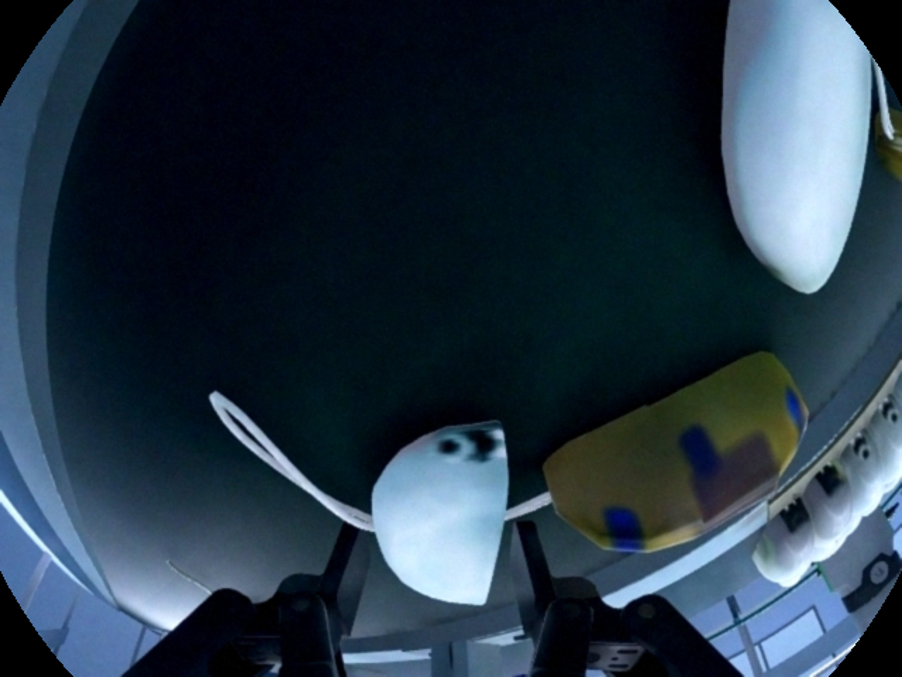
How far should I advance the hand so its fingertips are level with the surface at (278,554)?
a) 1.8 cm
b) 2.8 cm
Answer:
b) 2.8 cm
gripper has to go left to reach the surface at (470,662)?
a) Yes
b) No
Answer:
b) No
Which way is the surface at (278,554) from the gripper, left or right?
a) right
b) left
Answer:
b) left
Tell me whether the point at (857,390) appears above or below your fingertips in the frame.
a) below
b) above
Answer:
b) above
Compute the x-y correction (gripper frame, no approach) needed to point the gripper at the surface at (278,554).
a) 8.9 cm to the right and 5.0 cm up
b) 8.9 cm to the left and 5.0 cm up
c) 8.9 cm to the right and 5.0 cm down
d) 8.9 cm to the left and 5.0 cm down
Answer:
d) 8.9 cm to the left and 5.0 cm down
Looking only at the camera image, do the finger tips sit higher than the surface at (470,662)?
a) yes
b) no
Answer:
a) yes
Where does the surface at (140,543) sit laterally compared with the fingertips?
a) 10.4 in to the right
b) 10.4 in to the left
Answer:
b) 10.4 in to the left
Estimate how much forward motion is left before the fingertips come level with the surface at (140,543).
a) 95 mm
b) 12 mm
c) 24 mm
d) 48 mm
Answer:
d) 48 mm
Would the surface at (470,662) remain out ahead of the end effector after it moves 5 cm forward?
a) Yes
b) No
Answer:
b) No
